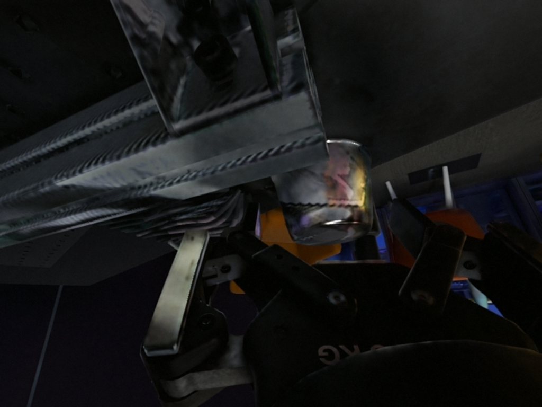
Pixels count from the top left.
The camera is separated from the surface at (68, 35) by eight centimetres.
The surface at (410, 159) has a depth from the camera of one hundred sixty-one centimetres.
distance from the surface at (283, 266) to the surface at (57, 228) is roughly fourteen centimetres
